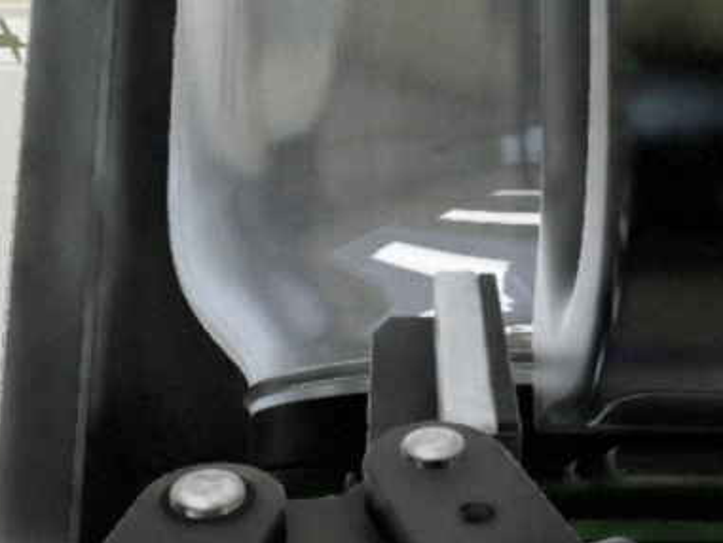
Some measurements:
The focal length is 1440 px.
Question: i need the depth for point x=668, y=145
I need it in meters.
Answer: 0.132 meters.

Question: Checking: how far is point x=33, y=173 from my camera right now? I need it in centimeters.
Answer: 26.9 centimeters.

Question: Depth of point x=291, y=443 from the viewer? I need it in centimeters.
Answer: 22.2 centimeters.

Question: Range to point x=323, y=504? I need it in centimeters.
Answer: 12.2 centimeters.

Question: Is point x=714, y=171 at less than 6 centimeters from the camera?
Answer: No.

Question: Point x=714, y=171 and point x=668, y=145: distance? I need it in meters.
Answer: 0.005 meters.

